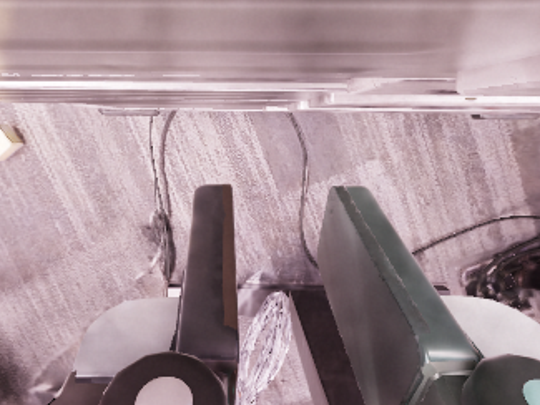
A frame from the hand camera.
finger-to-point (316, 85) gap: 10.7 cm
gap fingertips point (474, 70): 4.6 cm
point (246, 70) approach depth from the gripper tips: 1.4 cm
